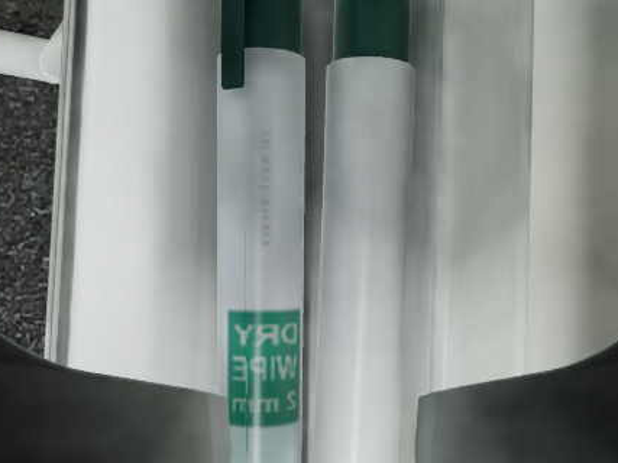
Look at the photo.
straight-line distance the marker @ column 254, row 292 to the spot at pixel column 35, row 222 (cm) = 68.2
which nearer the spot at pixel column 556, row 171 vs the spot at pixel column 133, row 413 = spot at pixel column 133, row 413
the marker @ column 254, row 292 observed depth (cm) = 14.1
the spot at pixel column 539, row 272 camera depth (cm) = 53.2
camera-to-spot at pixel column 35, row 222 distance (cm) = 76.7
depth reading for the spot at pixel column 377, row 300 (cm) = 15.2
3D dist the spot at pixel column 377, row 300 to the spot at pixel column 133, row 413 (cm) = 9.4
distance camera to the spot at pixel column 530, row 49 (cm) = 16.5
